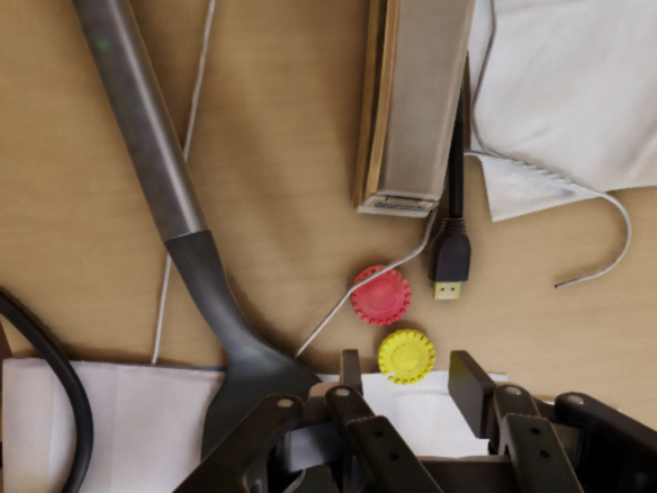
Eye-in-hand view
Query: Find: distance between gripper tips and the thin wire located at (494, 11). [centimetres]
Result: 16.6cm
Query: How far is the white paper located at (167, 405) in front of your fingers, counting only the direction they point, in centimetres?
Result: 2.5cm
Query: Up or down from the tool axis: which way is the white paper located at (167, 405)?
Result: Down
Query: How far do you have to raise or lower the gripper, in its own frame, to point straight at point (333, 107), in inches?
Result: Up: 4.7in
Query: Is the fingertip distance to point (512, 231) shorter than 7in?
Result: Yes
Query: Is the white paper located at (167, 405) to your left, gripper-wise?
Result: Yes
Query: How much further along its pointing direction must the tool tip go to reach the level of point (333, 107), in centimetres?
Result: 3.2cm
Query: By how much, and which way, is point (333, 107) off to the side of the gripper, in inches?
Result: Left: 1.2in
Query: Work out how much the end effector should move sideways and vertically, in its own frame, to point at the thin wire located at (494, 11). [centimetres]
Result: Right: 4.2cm / up: 15.8cm
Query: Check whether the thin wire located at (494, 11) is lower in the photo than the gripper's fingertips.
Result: No
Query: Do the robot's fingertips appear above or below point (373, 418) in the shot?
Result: Above
